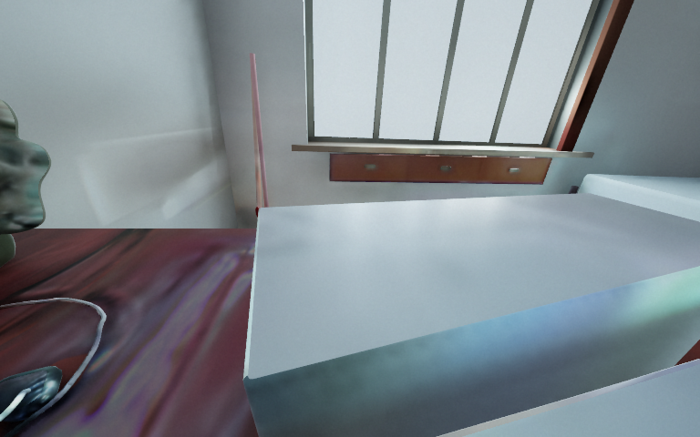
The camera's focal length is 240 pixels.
Question: Depth estimate for the white cable located at <85, 361>, please. (in centimeters)
Answer: approximately 17.8 cm

Question: Depth estimate for the keys located at <34, 391>, please. (in centimeters)
Answer: approximately 15.7 cm

Question: Depth estimate for the surface at <1, 429>, please. (in centimeters)
Answer: approximately 14.8 cm

Question: Depth estimate for the surface at <393, 325>, please. (in centimeters)
Answer: approximately 7.2 cm

Question: Depth estimate for the surface at <360, 207>, please. (in centimeters)
Answer: approximately 15.9 cm

Question: Depth estimate for the surface at <270, 262>, please. (in centimeters)
Answer: approximately 9.8 cm

